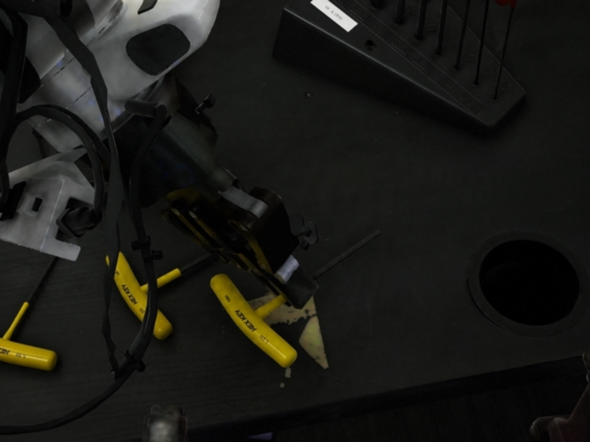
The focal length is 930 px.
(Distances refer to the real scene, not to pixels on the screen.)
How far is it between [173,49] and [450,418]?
40.77 inches

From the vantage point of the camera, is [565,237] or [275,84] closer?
[565,237]

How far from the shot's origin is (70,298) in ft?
2.18

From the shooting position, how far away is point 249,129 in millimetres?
753

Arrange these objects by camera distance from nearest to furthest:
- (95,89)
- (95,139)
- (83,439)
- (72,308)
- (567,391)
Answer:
(95,89)
(95,139)
(83,439)
(72,308)
(567,391)

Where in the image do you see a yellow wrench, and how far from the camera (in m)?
[232,294], 0.606 m

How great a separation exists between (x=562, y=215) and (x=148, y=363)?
0.33 metres

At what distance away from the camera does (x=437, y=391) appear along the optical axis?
2.103 ft

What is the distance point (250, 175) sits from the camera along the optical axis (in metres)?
0.73

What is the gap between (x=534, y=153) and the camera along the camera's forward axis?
739mm

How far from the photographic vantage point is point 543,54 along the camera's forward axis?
0.80 metres

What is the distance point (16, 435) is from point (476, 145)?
1.340ft

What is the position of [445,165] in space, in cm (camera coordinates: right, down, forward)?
(11.9, -4.4, 73.3)

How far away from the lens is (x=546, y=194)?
0.72m

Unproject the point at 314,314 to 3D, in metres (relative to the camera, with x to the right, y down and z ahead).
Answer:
(0.014, 0.066, 0.657)

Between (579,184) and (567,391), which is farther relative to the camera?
(567,391)

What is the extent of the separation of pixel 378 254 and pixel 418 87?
0.497ft

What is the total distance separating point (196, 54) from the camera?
2.626 ft
